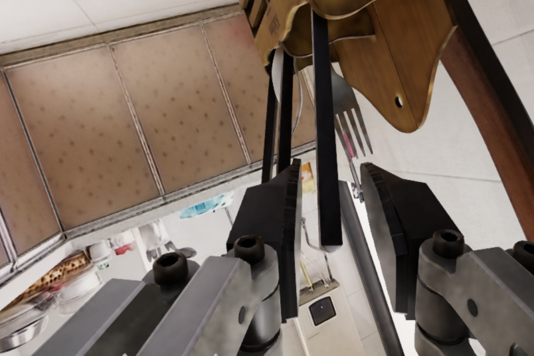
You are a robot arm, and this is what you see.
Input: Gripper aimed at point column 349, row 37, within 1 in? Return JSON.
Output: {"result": false}
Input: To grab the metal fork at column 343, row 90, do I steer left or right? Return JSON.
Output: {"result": "right"}
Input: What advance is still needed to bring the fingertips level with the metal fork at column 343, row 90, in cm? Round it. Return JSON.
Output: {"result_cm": 18}
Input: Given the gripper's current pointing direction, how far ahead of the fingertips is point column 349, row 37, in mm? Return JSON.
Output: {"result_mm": 116}
